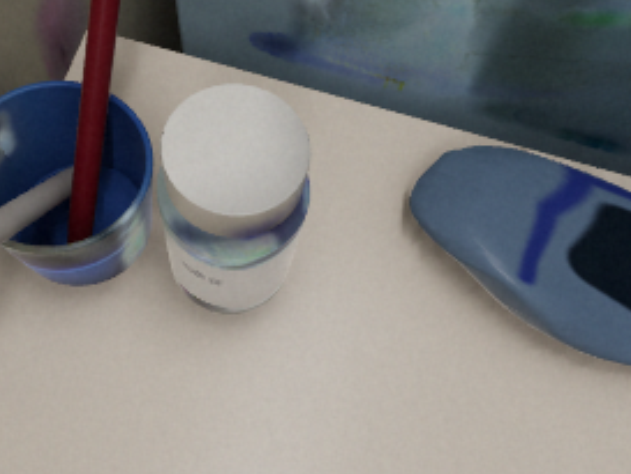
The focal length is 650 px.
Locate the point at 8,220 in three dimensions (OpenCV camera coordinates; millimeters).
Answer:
(-89, -5, 187)

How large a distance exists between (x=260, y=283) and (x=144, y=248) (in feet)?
0.198

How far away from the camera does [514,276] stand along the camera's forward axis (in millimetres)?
235

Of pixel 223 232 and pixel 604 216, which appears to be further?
pixel 604 216

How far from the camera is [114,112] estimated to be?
0.727ft

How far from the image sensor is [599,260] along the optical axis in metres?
0.244

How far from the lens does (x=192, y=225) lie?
0.596 feet

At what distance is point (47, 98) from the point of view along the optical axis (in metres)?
0.220

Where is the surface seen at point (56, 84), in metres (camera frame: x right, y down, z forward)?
(-0.086, -0.051, 0.216)

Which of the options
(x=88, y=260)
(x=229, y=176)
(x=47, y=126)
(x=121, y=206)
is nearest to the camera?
(x=229, y=176)

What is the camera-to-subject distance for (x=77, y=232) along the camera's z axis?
0.750ft

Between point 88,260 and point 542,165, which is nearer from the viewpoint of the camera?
point 88,260

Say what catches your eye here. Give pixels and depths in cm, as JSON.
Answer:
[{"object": "blue snack packet", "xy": [572, 250], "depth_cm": 24.3}, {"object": "small jar", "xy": [197, 269], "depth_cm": 20.2}]

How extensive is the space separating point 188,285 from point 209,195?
69mm

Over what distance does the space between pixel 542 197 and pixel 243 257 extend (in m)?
0.126

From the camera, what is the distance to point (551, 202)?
0.250m

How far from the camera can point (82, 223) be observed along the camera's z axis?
0.227 m

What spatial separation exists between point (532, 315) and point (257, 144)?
12.7 cm
